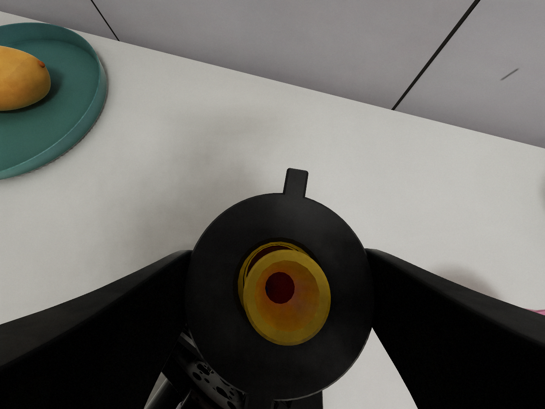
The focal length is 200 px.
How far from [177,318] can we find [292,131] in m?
0.220

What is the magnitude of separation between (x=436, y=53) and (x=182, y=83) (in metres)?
0.286

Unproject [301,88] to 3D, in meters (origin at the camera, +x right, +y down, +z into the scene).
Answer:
(0.038, -0.150, 0.258)

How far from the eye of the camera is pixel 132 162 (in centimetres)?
22.4

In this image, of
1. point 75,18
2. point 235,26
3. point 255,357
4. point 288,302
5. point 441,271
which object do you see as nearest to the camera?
point 255,357

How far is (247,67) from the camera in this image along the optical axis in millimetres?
268

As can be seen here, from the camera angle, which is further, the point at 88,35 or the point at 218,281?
the point at 88,35

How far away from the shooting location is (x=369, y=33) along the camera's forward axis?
0.193 meters

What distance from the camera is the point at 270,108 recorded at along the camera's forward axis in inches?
9.77

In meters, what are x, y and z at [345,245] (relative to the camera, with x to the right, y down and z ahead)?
(0.027, 0.015, 0.073)

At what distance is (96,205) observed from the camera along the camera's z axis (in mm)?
209

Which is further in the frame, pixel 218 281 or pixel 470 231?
pixel 470 231

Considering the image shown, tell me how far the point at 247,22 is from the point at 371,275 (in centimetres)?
27.6

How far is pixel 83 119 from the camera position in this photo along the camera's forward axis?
0.721 feet

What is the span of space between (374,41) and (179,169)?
0.243 m

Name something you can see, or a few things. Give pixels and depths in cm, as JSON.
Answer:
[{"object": "yellow flanged tube", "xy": [313, 307], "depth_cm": 4.8}]

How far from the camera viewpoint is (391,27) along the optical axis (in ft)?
0.606

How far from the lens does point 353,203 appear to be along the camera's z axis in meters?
0.212
